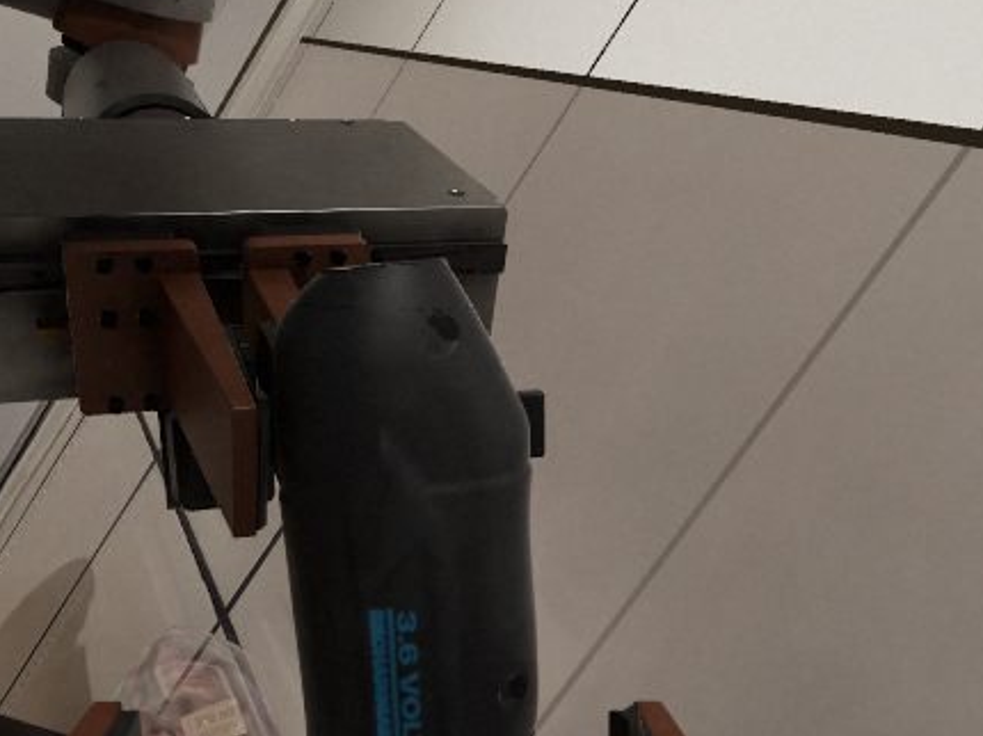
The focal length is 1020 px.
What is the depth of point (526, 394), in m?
0.181
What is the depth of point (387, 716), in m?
0.181
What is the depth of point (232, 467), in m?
0.176
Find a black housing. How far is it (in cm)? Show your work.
Position in the image: (453, 444)
Edge pixels: (286, 561), (532, 546)
Apparent span = sqrt((532 - 286)^2 + (561 - 546)^2) = 246 px
Real span ≈ 4.4 cm
Depth = focal length * real span / apparent span = 1020 * 4.4 / 246 = 18.2 cm
